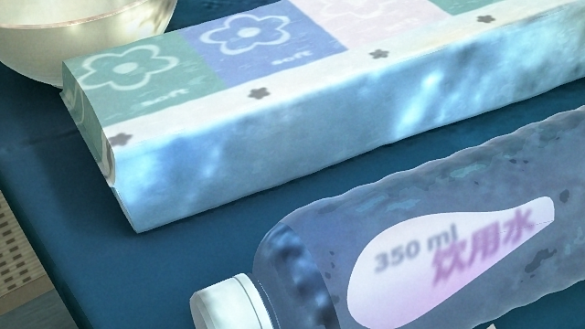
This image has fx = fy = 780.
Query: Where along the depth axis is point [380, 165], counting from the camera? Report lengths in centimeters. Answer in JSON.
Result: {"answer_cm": 34.6}
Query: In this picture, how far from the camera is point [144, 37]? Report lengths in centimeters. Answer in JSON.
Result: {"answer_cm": 37.3}
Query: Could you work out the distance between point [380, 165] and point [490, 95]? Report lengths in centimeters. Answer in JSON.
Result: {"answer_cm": 6.4}
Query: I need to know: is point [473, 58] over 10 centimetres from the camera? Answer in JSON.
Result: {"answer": true}
